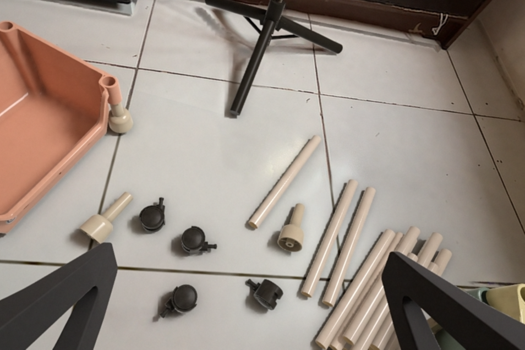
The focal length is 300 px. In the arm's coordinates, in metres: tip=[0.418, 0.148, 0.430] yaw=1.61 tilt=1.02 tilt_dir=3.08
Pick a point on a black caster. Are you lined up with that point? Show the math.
Black caster: pixel (180, 301)
Going straight down, the gripper lands at: (199, 315)
Offset right in the image: about -0.029 m
Offset up in the image: about 0.015 m
Image right, in the arm's axes = (cos(yaw), sin(yaw)) = (cos(1.61), sin(1.61)) = (-0.039, 0.999)
Image up, in the arm's axes = (-sin(yaw), cos(yaw)) = (-0.999, -0.039)
Move = offset right * image right + offset up * image up = -0.029 * (-0.039, 0.999) + 0.015 * (-0.999, -0.039) = (-0.014, -0.030) m
New position = tip + move = (0.418, 0.148) + (-0.014, -0.030) = (0.404, 0.118) m
Length of the move = sqrt((-0.014)^2 + (-0.030)^2) = 0.033 m
Lined up (within 0.02 m)? 0.033 >= 0.02, so no
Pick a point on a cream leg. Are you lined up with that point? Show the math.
Cream leg: pixel (95, 228)
Going straight down, the gripper lands at: (199, 315)
Offset right in the image: about -0.163 m
Offset up in the image: about 0.108 m
Image right, in the arm's axes = (cos(yaw), sin(yaw)) = (cos(1.61), sin(1.61)) = (-0.039, 0.999)
Image up, in the arm's axes = (-sin(yaw), cos(yaw)) = (-0.999, -0.039)
Move = offset right * image right + offset up * image up = -0.163 * (-0.039, 0.999) + 0.108 * (-0.999, -0.039) = (-0.102, -0.167) m
New position = tip + move = (0.418, 0.148) + (-0.102, -0.167) = (0.316, -0.019) m
Length of the move = sqrt((-0.102)^2 + (-0.167)^2) = 0.196 m
Lined up (within 0.02 m)? 0.196 >= 0.02, so no
